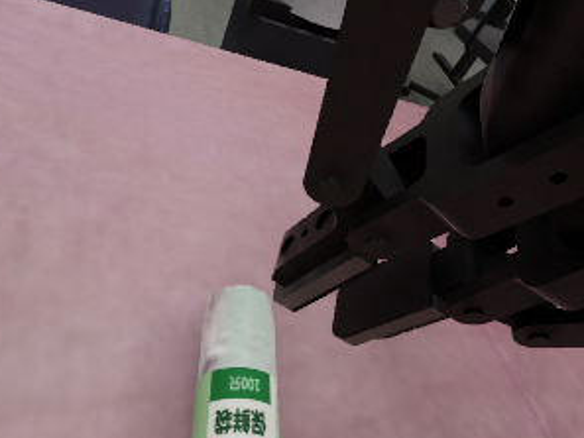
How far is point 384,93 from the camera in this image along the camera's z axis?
76 mm

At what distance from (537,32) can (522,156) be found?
0.019 metres

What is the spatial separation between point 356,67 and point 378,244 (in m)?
0.042

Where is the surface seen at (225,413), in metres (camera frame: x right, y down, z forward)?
(-0.025, 0.074, 0.173)

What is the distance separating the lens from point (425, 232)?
98mm

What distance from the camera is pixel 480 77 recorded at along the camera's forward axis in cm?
9.8

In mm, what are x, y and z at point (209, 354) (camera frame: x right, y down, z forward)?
(-35, 58, 194)

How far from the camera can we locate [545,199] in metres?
0.079

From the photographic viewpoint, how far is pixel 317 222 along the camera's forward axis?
0.122 meters

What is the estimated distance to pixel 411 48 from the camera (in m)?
0.069

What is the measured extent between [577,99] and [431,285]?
0.063 metres

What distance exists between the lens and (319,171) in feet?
0.298

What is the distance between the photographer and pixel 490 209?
8.3cm

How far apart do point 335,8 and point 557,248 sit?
1.696ft

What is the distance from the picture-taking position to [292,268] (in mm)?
125

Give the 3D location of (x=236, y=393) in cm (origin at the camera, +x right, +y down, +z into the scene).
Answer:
(-2.2, 6.9, 17.8)

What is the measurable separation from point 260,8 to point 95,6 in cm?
18.7

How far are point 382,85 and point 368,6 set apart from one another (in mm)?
13
